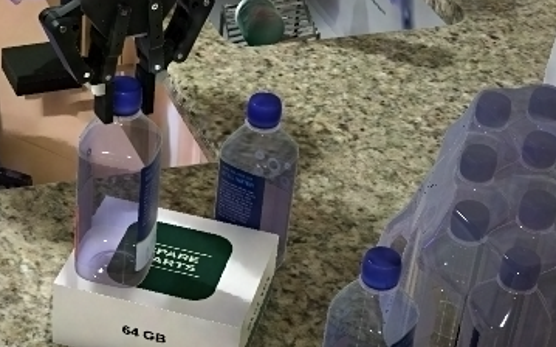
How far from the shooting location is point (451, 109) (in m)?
1.641

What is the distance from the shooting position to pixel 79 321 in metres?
1.232

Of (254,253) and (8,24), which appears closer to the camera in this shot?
(254,253)

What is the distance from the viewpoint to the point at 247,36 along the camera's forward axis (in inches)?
69.11

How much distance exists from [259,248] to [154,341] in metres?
0.130

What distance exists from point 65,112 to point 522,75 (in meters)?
0.548

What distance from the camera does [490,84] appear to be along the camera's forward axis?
5.563ft

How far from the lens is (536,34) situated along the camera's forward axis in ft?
5.931

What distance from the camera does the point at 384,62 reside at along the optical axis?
5.619 ft

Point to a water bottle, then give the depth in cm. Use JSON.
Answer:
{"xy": [257, 199], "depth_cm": 128.9}

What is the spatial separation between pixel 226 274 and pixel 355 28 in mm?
982

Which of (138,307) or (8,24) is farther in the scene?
(8,24)

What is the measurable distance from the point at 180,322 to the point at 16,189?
1.002 feet

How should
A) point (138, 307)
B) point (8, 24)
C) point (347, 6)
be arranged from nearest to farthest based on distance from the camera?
point (138, 307)
point (8, 24)
point (347, 6)

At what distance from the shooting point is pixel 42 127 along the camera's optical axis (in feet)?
5.695

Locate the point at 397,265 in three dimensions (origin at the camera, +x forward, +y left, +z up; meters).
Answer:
(1.097, -0.089, -0.069)

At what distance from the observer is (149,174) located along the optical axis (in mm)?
1150

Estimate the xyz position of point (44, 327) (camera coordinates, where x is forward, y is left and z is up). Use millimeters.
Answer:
(1268, 203, -134)
